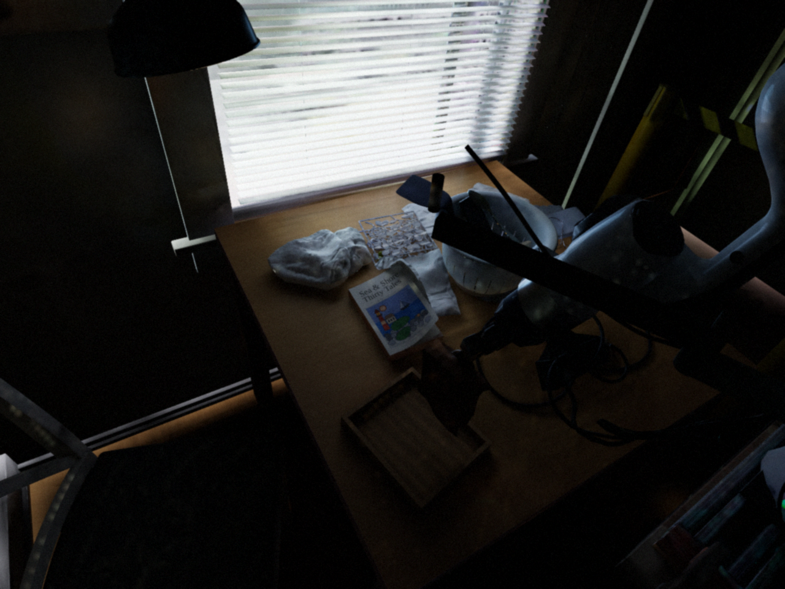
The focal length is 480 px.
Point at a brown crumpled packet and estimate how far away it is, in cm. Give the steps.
Position in the image: (441, 375)
Opposite edges: (423, 363), (475, 408)
Size in the image = √((475 - 423)² + (408 - 363)²) = 69 px
Physical size ≈ 11.2 cm
Distance = focal length × physical size / size in the image = 480 × 11.2 / 69 = 77.9 cm
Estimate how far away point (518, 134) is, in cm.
153.6
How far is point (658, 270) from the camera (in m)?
0.498
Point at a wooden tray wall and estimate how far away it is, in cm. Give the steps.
Position in the image: (444, 484)
Opposite edges: (416, 511), (489, 442)
Size in the image = √((489 - 416)² + (511 - 442)²) = 100 px
Physical size ≈ 16.9 cm
Distance = focal length × physical size / size in the image = 480 × 16.9 / 100 = 81.1 cm
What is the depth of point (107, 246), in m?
1.105
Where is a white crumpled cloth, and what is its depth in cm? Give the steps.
Position in the image: (292, 264)
Opposite edges: (280, 277), (365, 243)
Size in the image = √((365 - 280)² + (277 - 243)²) = 92 px
Physical size ≈ 21.4 cm
Distance = focal length × physical size / size in the image = 480 × 21.4 / 92 = 111.7 cm
